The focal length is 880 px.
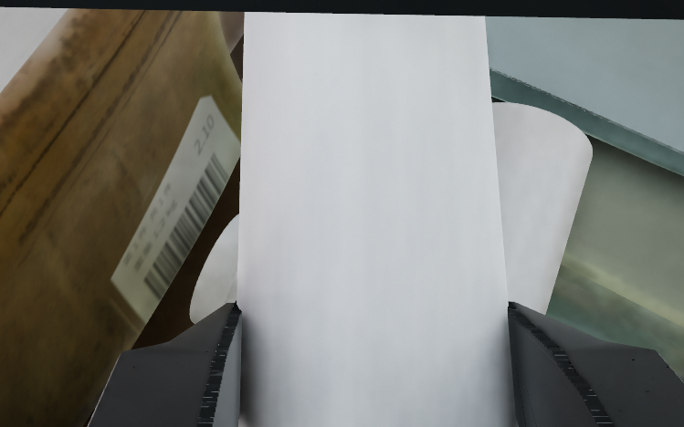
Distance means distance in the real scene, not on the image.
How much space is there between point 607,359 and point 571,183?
172 millimetres

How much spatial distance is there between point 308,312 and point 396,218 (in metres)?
0.018

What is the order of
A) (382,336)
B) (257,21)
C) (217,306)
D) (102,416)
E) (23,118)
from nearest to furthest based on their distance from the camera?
(102,416)
(382,336)
(257,21)
(23,118)
(217,306)

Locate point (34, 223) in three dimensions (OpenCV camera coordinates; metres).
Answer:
(-0.079, 0.002, 0.221)

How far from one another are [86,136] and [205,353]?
0.138m

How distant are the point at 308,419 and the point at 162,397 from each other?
26mm

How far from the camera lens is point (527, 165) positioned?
269 mm

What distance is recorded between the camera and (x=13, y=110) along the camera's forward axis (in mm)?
208

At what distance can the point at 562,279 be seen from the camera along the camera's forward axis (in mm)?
313

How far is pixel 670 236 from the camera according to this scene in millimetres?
317

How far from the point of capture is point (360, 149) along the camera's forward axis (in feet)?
0.424

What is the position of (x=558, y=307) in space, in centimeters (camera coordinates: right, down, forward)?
(8.1, 3.5, 33.1)

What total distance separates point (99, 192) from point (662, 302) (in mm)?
191

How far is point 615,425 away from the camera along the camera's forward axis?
94mm

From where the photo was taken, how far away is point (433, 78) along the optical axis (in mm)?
136

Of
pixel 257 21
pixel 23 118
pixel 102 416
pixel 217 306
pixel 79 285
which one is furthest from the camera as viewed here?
pixel 217 306

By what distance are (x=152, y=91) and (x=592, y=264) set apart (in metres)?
0.160

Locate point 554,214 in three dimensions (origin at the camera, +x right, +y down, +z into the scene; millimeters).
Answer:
(65, 0, 269)

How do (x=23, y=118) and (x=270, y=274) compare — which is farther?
(x=23, y=118)

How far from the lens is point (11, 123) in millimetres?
207

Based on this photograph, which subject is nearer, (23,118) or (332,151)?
(332,151)

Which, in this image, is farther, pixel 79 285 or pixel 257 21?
pixel 79 285

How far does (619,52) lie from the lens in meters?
0.308
